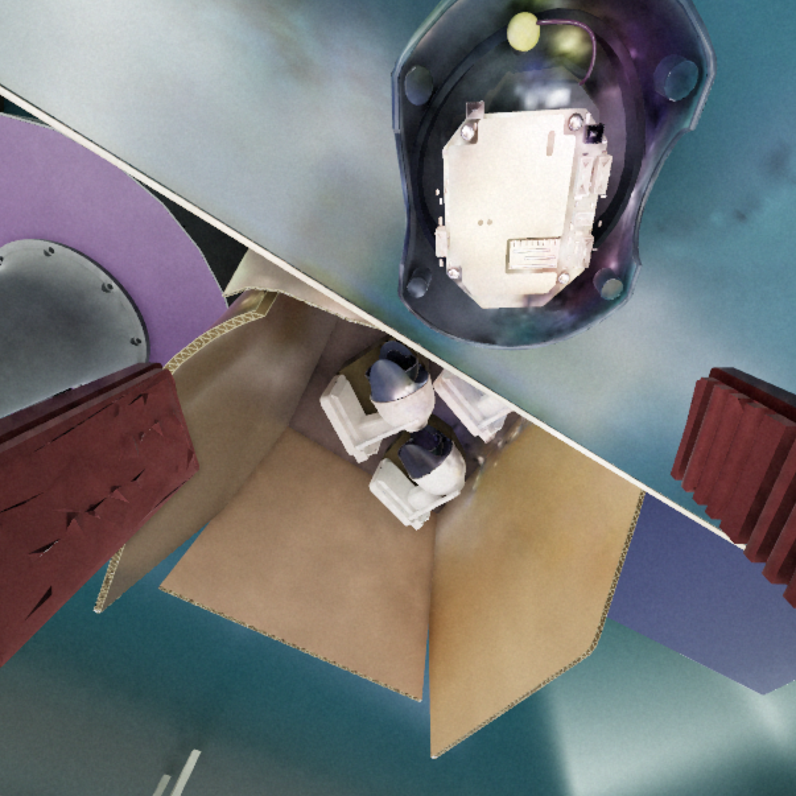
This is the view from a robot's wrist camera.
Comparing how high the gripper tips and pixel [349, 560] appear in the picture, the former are higher.
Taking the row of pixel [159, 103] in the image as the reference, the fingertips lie below it.
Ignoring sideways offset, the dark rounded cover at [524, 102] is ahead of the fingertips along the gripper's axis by 0.110 m.
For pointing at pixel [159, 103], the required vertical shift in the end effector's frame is up.
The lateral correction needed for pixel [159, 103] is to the left.
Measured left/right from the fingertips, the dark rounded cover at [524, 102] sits 0.029 m right.
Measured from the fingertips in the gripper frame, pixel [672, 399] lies 0.141 m right, 0.059 m down and 0.163 m forward.
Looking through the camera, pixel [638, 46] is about 0.123 m away.
